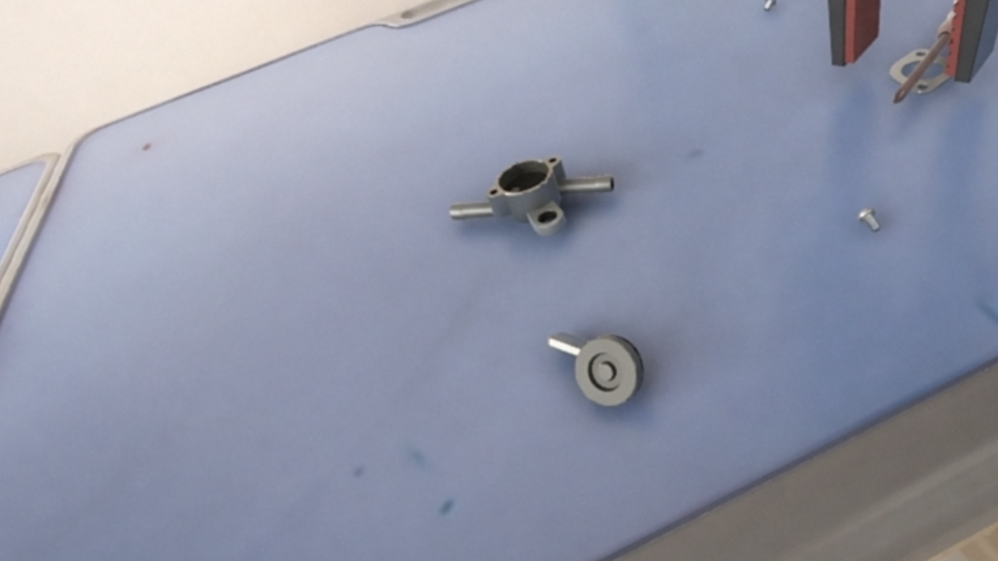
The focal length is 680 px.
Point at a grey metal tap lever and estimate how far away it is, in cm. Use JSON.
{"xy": [620, 368], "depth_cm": 16.4}
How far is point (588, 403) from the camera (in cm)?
17.1
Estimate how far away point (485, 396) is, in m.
0.181
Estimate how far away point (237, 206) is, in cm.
28.8
